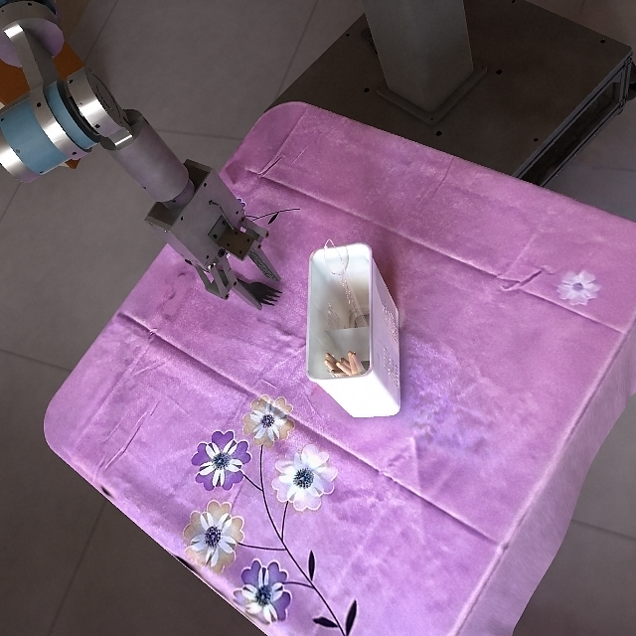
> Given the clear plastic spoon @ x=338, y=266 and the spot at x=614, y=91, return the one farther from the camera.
The spot at x=614, y=91
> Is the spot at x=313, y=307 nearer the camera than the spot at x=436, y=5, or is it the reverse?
The spot at x=313, y=307
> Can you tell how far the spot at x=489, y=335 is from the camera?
819 mm
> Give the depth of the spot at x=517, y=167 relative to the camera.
1369 mm
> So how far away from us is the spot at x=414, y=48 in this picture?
1313 mm
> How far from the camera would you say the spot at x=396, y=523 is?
765 mm
